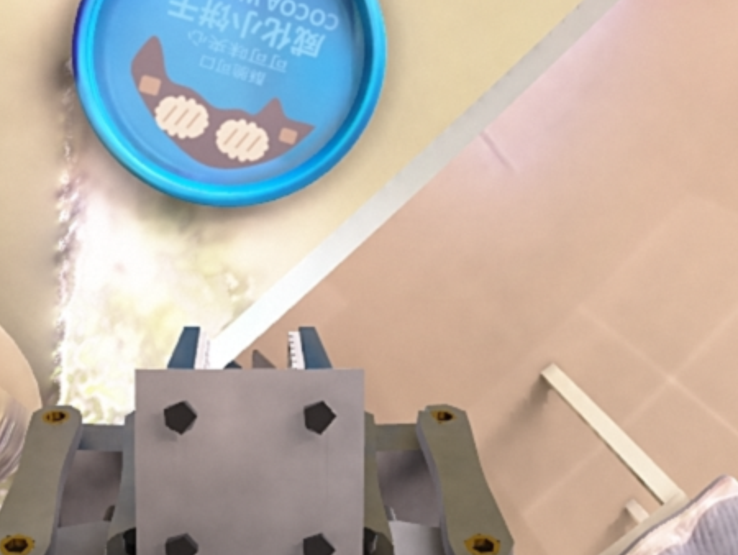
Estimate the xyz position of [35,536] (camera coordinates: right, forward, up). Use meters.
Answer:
(-0.053, 0.108, -0.043)

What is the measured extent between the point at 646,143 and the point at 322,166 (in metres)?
1.062

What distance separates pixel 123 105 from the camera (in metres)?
0.260

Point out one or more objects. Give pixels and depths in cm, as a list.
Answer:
- blue round lid (238, 7): 25.8 cm

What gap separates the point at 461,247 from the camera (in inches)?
46.42

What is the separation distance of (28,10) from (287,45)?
0.323 feet

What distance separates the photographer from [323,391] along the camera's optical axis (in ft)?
0.287

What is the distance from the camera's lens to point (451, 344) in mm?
1232

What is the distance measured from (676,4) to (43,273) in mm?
1169

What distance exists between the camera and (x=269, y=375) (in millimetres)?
87

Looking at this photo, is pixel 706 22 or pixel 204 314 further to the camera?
pixel 706 22

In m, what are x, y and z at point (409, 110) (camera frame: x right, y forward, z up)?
(0.017, 0.293, 0.065)

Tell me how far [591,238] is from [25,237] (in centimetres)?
109.0

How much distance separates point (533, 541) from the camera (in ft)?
4.703

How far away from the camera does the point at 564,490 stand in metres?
1.406

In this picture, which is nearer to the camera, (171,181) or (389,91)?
(171,181)

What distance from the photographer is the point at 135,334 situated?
11.63 inches

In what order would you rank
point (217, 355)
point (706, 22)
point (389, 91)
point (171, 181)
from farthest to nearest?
point (706, 22) → point (217, 355) → point (389, 91) → point (171, 181)
